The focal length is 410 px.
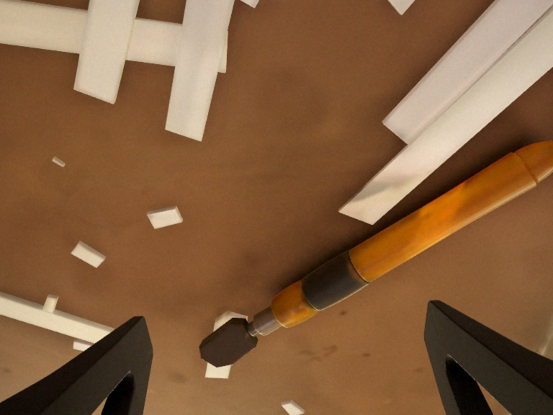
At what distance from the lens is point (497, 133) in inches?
5.45

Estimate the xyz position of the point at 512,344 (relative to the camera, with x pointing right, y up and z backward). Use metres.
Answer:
(0.047, -0.027, -0.081)

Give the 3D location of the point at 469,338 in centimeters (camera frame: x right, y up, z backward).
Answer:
(4.1, -2.8, -8.8)

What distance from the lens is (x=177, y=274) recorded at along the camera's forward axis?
17.6cm

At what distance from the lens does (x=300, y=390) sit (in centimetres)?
22.0

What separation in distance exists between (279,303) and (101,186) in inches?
3.27

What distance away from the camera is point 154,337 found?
19.9 cm

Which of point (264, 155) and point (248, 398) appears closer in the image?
point (264, 155)

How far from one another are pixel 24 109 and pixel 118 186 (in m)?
0.039

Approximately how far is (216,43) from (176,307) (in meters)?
0.119

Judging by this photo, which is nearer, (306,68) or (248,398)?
(306,68)

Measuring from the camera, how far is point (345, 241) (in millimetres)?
165

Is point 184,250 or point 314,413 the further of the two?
point 314,413

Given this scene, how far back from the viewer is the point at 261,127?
13.9cm

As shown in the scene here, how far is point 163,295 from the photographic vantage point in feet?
0.602

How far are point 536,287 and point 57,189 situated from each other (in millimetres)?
199

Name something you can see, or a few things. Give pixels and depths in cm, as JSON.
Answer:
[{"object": "orange handled glass cutter", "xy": [218, 348], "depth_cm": 18.2}, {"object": "white chip", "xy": [78, 251], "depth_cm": 16.7}, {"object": "white strip", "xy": [507, 75], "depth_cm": 12.0}]

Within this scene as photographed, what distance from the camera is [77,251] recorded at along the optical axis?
16.7 cm
